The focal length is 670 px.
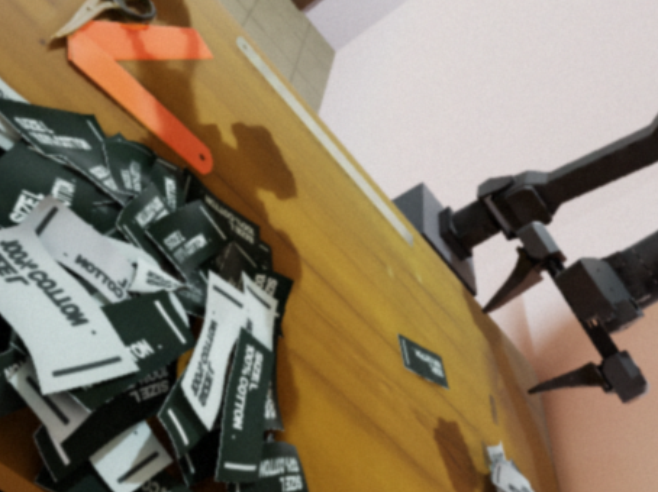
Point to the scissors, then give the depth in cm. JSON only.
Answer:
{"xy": [87, 13], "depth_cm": 52.7}

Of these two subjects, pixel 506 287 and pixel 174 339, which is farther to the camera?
pixel 506 287

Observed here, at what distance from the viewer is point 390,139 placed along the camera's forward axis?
2.13 metres

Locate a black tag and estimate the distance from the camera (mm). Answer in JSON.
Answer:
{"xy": [413, 362], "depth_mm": 720}

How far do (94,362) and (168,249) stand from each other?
117 millimetres

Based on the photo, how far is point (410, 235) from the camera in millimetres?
894

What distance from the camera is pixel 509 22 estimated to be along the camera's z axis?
2.16 m

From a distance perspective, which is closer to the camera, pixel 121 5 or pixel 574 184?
pixel 121 5

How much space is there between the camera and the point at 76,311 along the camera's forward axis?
34.2 centimetres

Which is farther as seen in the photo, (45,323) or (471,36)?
(471,36)

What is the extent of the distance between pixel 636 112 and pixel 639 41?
0.965ft

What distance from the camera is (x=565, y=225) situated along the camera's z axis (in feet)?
4.13

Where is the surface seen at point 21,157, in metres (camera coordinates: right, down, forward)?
(-0.180, -0.053, 0.394)

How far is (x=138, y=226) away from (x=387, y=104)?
203.8cm

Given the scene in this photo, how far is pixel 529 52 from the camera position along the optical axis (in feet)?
6.21

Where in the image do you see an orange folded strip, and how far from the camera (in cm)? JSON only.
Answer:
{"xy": [89, 57], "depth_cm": 51.2}

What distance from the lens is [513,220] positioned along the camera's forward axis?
95.3cm

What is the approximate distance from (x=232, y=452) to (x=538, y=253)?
0.38 metres

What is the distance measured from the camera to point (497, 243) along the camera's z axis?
136.1 cm

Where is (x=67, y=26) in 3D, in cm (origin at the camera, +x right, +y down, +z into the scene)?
(-19.8, -16.6, 50.0)
